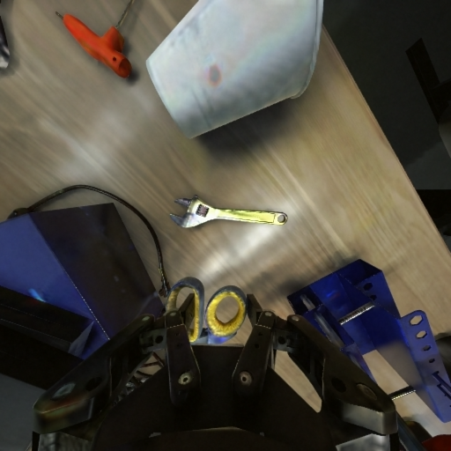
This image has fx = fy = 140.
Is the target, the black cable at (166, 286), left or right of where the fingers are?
left
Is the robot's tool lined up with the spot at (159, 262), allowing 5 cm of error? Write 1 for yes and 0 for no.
0
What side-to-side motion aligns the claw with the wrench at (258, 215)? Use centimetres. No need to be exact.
right 5 cm
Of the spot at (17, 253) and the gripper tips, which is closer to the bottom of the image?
the gripper tips
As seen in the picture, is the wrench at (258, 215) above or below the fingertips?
above
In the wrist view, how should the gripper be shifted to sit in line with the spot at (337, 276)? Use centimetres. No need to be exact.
right 17 cm, up 1 cm
